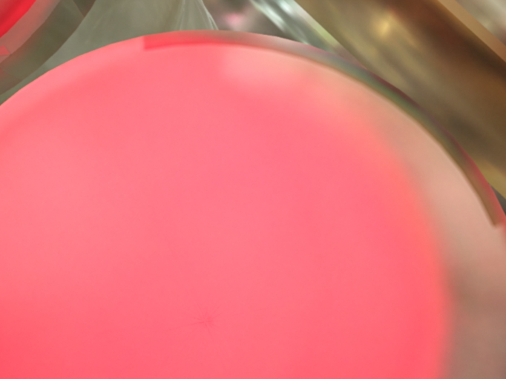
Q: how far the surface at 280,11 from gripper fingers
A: 118mm.
